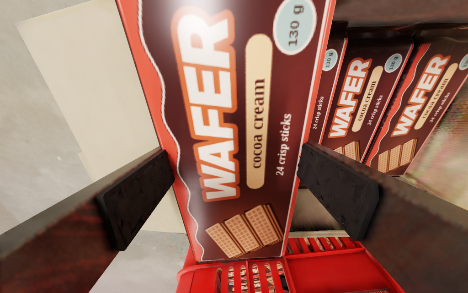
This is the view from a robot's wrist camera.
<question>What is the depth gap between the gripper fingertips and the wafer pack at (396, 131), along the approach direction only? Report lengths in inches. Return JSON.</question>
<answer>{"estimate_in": 4.4}</answer>
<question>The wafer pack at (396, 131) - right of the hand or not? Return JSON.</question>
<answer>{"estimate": true}</answer>
